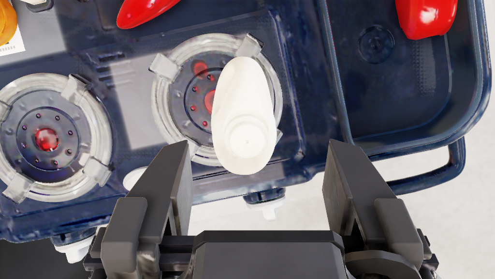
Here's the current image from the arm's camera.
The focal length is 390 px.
the white bottle width (real)	29 mm
depth reading for the knob located at 267,206	261 mm
depth to the white bottle	159 mm
